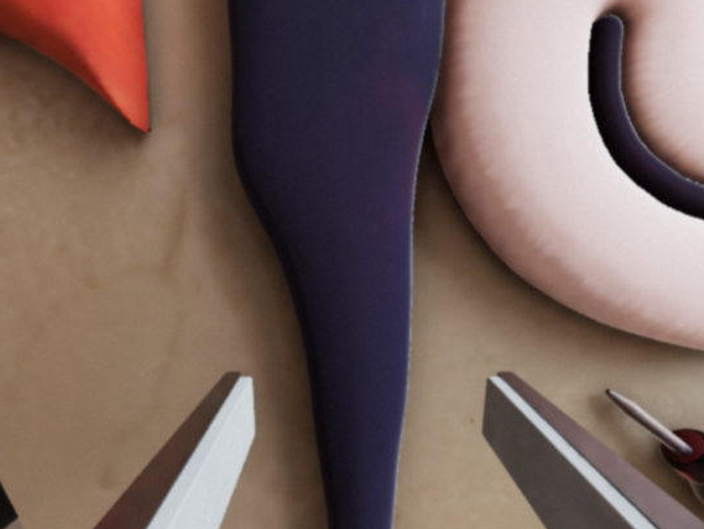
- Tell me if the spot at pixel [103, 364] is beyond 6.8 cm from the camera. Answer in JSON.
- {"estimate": true}
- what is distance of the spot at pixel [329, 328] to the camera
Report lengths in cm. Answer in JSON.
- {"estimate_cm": 11.8}
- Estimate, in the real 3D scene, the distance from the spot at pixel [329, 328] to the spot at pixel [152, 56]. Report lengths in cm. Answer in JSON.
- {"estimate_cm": 13.9}
